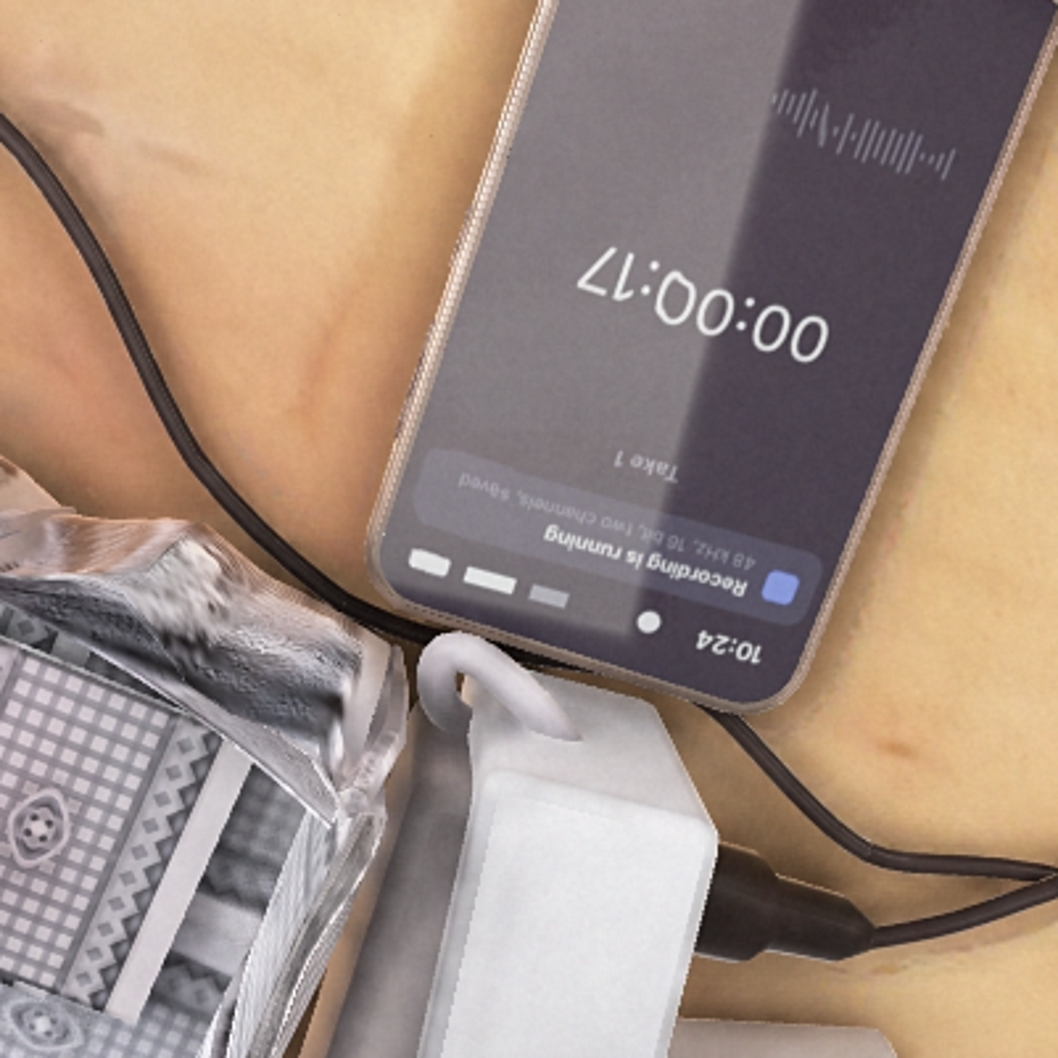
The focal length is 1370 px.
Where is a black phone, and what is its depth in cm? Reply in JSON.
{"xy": [716, 46], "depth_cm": 21.2}
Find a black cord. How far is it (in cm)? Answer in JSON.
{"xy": [808, 924], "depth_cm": 23.5}
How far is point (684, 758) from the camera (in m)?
0.245
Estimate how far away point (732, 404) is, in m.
0.222
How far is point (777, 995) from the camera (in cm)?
25.4
